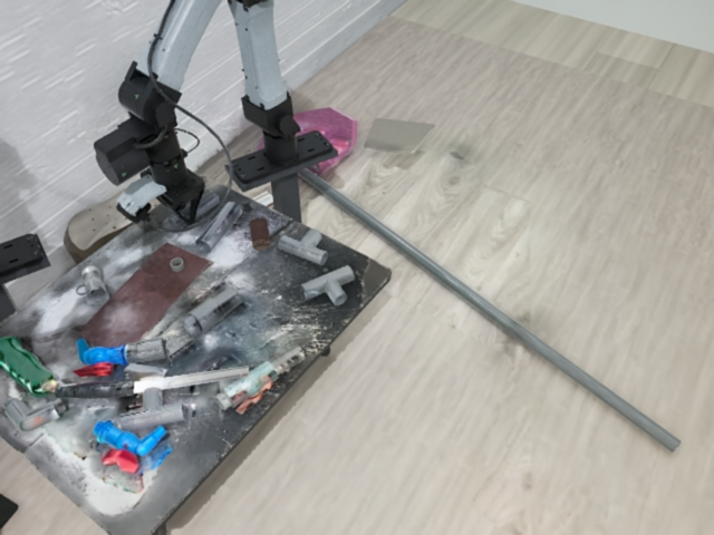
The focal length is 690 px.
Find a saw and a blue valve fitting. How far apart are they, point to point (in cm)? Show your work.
Saw: at (161, 382), depth ≈ 99.8 cm
Blue valve fitting: at (144, 352), depth ≈ 102.5 cm
Difference across the image ≈ 5.2 cm
Depth difference = 102.5 − 99.8 = 2.7 cm
Straight-line distance = √(difference across the image² + depth difference²) = √(5.2² + 2.7²) = 5.9 cm
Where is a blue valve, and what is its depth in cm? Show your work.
Position in the image: (115, 435)
Edges: (125, 472), (129, 432)
Size in the image = √((129 − 125)² + (472 − 432)²) = 40 px
Real size ≈ 5.2 cm
Distance from the camera = focal length × real size / size in the image = 690 × 5.2 / 40 = 89.7 cm
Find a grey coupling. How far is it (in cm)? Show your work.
Position in the image: (201, 320)
Edges: (185, 329), (238, 293)
Size in the image = √((238 − 185)² + (329 − 293)²) = 64 px
Real size ≈ 9.9 cm
Distance from the camera = focal length × real size / size in the image = 690 × 9.9 / 64 = 106.7 cm
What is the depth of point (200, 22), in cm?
102.7
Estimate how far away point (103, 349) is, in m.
1.03
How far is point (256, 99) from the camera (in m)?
1.22
